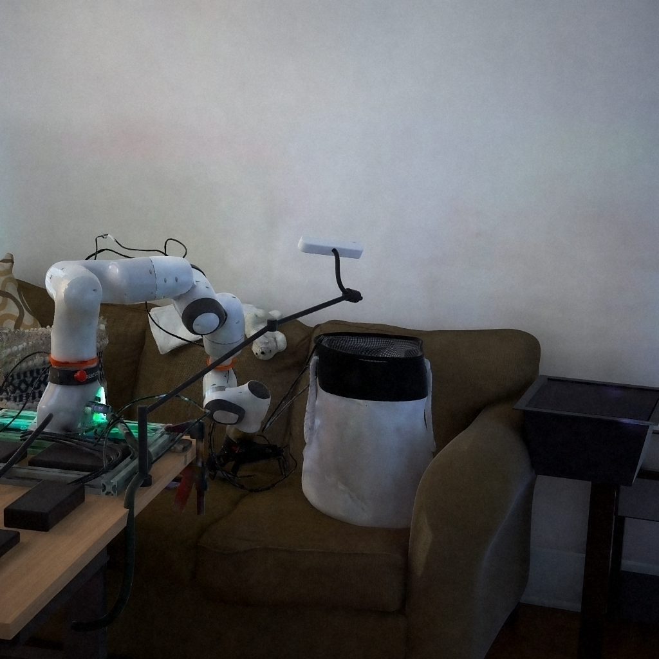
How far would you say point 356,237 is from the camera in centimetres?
439.3

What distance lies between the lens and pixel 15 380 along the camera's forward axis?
393.8 centimetres

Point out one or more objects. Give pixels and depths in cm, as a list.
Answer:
- black clothes hanger [267,423]: 364.8 cm
- dark bin [570,432]: 368.8 cm

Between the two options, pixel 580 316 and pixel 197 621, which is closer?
pixel 197 621

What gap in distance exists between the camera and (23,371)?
3941 mm

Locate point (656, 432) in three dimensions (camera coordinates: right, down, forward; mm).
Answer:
(968, 304, 4182)

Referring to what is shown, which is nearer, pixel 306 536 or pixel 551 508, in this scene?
pixel 306 536

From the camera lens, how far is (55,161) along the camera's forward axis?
466.1cm

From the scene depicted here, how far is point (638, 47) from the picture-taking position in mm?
4016

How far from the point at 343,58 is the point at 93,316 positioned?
52.55 inches

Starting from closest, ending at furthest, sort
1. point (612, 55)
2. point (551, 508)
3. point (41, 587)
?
point (41, 587)
point (612, 55)
point (551, 508)

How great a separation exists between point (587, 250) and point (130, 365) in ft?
4.74

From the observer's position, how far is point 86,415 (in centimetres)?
343.9

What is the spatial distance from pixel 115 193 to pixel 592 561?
1.93 metres

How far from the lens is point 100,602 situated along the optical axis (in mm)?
3681

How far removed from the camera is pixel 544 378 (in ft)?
13.02

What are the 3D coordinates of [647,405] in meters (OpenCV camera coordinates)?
(0.848, 0.201, 3.761)

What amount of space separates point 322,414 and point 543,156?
105.8cm
